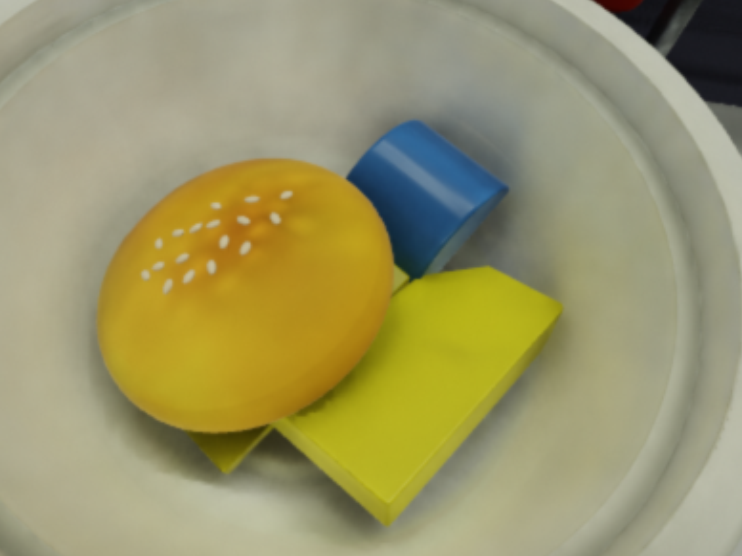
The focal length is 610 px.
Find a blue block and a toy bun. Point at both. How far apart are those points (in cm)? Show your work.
Blue block: at (415, 209), depth: about 14.2 cm
Toy bun: at (230, 270), depth: about 11.9 cm
Offset across the image: about 4.2 cm
Depth offset = 14.2 - 11.9 = 2.3 cm
Straight-line distance = sqrt(offset across the image^2 + depth offset^2) = sqrt(4.2^2 + 2.3^2) = 4.8 cm
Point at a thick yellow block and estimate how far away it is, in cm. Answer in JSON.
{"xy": [435, 373], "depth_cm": 12.4}
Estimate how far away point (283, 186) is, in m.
0.131
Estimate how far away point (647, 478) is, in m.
0.089
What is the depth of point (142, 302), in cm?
12.2
